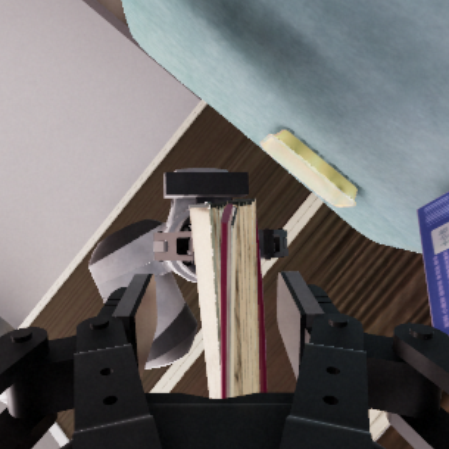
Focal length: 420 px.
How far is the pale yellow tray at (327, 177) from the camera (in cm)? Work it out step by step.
Physical span ≈ 18.9 cm
Opposite edges: (269, 134), (356, 205)
Span in the image = √((356 - 269)² + (205 - 134)²) = 112 px
Distance = focal length × physical span / span in the image = 420 × 18.9 / 112 = 70.9 cm
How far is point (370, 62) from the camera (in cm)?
38.4
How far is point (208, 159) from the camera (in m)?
1.378
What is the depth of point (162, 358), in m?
0.508
